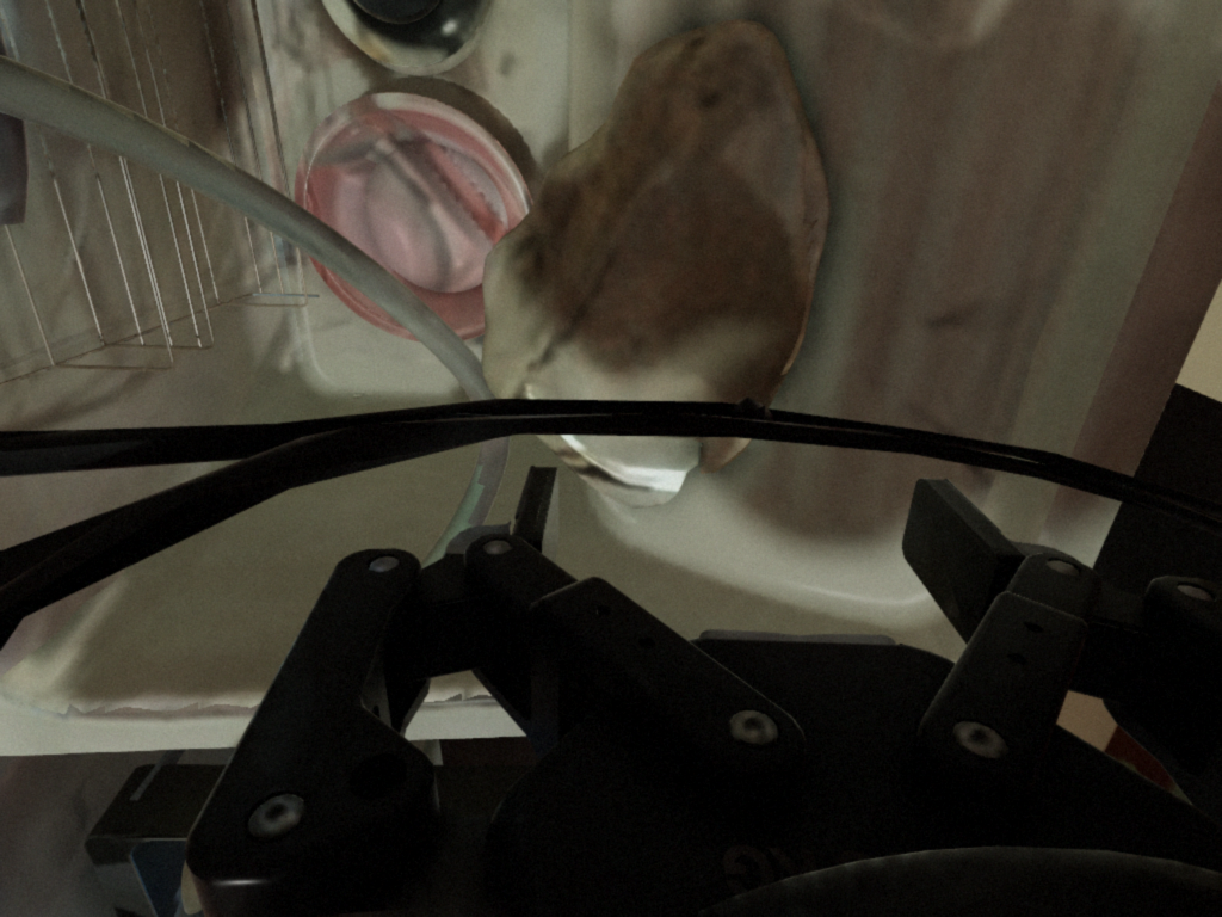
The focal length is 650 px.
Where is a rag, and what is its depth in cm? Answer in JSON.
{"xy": [690, 277], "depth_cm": 26.0}
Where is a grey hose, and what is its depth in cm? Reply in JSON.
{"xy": [148, 136], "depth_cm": 21.2}
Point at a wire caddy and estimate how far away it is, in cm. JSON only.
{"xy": [128, 185], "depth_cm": 25.1}
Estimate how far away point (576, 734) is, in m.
0.081
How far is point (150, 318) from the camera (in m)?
0.347
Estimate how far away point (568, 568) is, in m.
0.353
